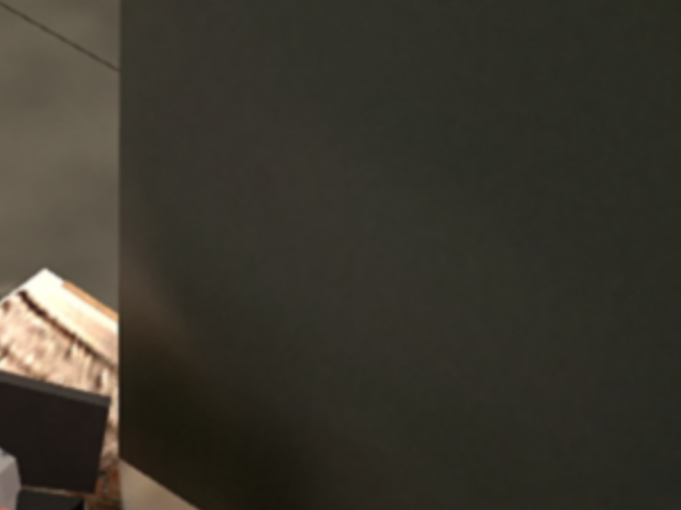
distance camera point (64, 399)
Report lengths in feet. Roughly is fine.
8 feet
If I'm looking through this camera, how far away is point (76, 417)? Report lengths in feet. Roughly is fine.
8 feet
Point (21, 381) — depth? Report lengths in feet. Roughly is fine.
8 feet
